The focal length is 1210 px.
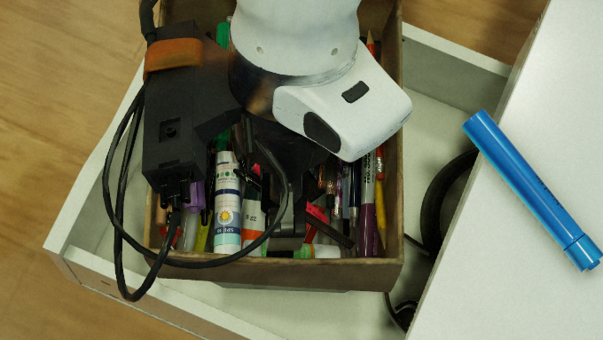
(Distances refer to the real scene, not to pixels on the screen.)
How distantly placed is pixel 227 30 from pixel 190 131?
0.260 metres

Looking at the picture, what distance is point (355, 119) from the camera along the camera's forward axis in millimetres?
796

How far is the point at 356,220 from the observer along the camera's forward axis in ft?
3.317

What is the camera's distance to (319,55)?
785 millimetres

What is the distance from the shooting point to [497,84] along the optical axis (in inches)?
43.72

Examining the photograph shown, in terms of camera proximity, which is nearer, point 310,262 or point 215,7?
point 310,262

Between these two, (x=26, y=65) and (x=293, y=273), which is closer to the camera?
(x=293, y=273)

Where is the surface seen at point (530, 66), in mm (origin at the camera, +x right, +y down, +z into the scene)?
(150, -68, 794)

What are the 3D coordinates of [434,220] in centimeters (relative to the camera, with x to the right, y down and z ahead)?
(12.7, 4.8, 115.8)

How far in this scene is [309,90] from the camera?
79.8 centimetres

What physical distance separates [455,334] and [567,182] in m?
0.123

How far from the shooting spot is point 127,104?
3.523ft

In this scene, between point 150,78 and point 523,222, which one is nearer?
point 523,222

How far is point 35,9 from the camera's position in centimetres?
158.4

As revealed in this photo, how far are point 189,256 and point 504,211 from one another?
276 mm

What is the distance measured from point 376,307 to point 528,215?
1.303 ft

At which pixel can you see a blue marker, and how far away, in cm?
(518, 177), 75.3 cm

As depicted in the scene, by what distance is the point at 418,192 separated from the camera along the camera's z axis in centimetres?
117.6
